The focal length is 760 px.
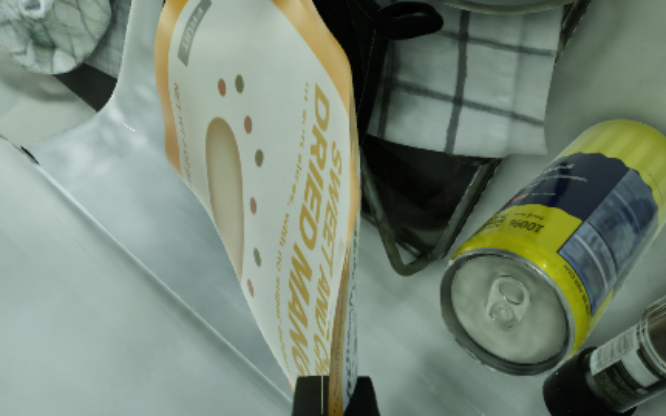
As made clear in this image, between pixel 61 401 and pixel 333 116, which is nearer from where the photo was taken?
pixel 333 116

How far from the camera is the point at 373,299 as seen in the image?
0.52 metres

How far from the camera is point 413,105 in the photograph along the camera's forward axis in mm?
397

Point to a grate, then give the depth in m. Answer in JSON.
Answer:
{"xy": [371, 192], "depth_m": 0.449}

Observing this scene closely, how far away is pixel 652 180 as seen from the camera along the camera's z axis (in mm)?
335

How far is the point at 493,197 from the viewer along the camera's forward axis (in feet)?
1.45

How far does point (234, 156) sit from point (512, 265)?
111mm

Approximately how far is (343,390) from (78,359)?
319 mm

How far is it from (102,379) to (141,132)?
235 millimetres

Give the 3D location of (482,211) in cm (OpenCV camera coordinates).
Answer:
(8.8, 0.2, 45.1)

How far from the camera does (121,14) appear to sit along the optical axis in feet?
2.73

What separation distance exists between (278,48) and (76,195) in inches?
15.43

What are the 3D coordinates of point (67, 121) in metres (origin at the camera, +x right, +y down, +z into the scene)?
(-0.329, -0.107, 0.929)

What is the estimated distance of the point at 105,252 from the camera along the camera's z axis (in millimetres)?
459

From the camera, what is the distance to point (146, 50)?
55.9 cm

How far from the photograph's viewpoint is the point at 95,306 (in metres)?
0.44

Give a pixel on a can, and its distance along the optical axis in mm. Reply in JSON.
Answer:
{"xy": [515, 266], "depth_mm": 275}

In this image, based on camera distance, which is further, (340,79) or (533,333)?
(533,333)
